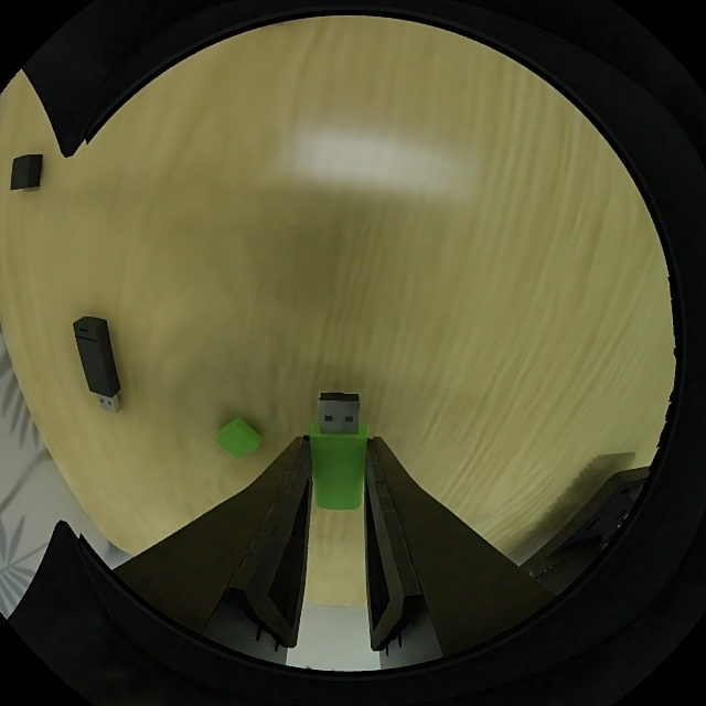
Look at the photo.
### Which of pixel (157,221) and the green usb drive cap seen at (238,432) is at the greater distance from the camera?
green usb drive cap seen at (238,432)

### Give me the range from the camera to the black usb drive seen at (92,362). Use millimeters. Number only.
103

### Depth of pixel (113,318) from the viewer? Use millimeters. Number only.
103

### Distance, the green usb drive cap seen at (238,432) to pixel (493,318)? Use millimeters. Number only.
114

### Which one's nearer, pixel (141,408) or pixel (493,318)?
pixel (493,318)

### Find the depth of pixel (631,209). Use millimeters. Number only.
80

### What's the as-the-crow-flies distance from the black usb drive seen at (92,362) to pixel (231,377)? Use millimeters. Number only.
72

